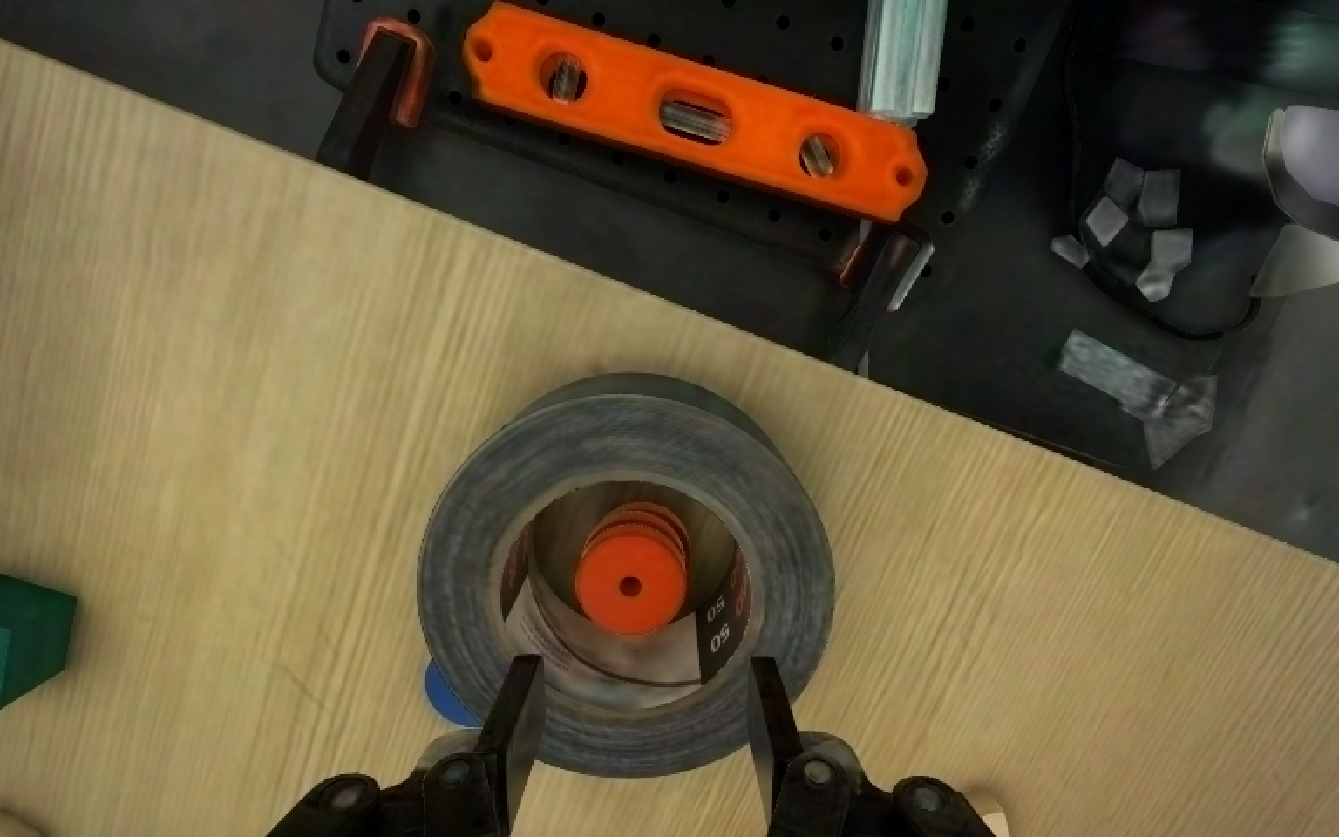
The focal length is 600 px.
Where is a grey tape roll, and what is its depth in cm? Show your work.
Position in the image: (476, 586)
Edges: (470, 713), (780, 455)
Size in the image = sqrt((780 - 470)^2 + (713 - 455)^2) = 403 px
Physical size: about 12.6 cm
Depth = focal length * physical size / size in the image = 600 * 12.6 / 403 = 18.8 cm
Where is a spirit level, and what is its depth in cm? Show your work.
Position in the image: (522, 67)
Edges: (463, 46), (922, 188)
Size in the image = sqrt((922 - 463)^2 + (188 - 46)^2) = 480 px
Physical size: about 20.2 cm
Depth = focal length * physical size / size in the image = 600 * 20.2 / 480 = 25.2 cm
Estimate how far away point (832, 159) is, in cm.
26.6
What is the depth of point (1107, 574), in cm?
23.3
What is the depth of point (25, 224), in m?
0.20
